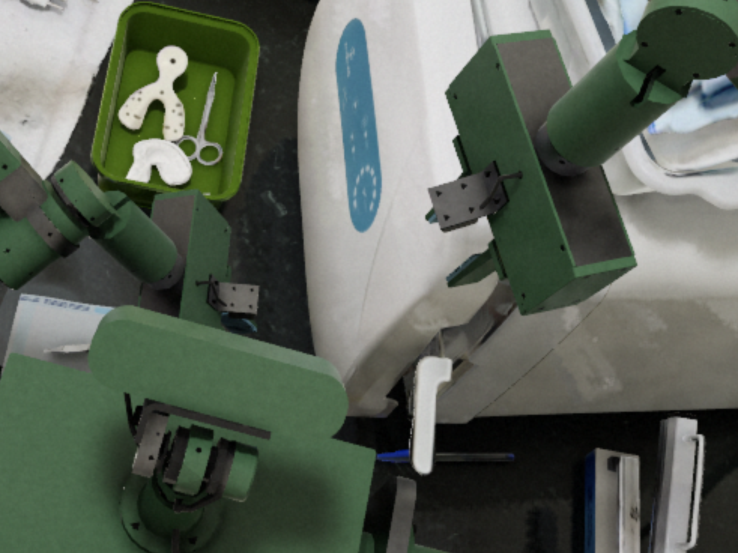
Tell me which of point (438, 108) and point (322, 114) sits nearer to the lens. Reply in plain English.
Point (438, 108), I think.
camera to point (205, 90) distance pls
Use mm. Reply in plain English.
1418 mm or so.
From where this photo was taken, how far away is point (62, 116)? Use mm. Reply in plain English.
Point (62, 116) sits about 1368 mm away.
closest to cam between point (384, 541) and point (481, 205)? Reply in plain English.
That's point (481, 205).
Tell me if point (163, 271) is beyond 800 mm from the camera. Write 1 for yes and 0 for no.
1
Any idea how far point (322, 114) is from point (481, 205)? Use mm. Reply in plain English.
Roughly 446 mm.
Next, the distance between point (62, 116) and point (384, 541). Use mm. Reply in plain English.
~653 mm
